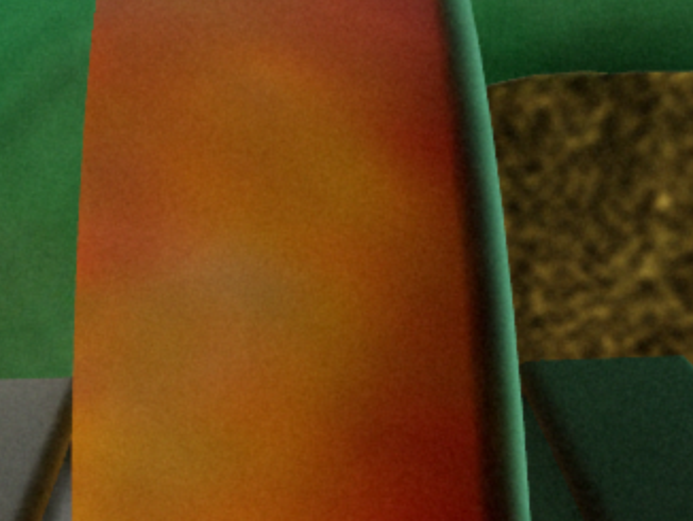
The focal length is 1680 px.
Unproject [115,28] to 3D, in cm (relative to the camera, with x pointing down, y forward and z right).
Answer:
(-0.7, 4.8, -0.7)

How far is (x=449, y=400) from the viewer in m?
0.041

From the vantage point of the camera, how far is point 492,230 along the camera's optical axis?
0.147ft

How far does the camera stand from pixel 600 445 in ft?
0.179

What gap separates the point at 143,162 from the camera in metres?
0.044

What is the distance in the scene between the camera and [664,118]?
0.173m

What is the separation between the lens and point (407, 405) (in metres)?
0.041

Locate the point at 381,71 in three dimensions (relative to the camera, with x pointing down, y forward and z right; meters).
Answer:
(-0.005, 0.047, 0.001)

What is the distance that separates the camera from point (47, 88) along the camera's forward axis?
0.786ft

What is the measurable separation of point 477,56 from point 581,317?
0.133 metres

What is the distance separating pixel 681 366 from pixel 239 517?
28 millimetres

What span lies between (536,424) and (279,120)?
0.019 m

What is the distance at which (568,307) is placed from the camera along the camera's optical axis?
0.594 ft
